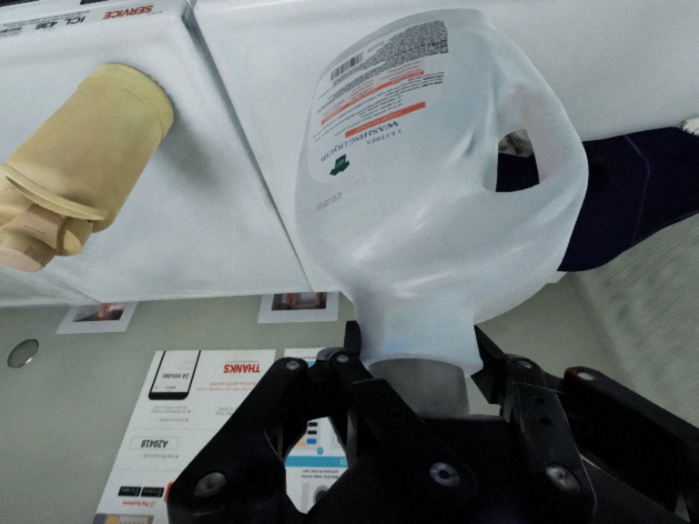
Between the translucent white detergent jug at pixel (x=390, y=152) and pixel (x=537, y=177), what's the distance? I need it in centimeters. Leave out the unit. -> 29.4
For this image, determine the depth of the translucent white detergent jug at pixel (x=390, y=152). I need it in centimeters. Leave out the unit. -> 16.1
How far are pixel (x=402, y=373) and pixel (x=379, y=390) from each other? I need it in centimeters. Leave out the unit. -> 4.0
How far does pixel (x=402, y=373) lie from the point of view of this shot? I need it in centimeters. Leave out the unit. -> 12.4
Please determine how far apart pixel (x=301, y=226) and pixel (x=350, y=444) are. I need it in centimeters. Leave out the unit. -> 11.7
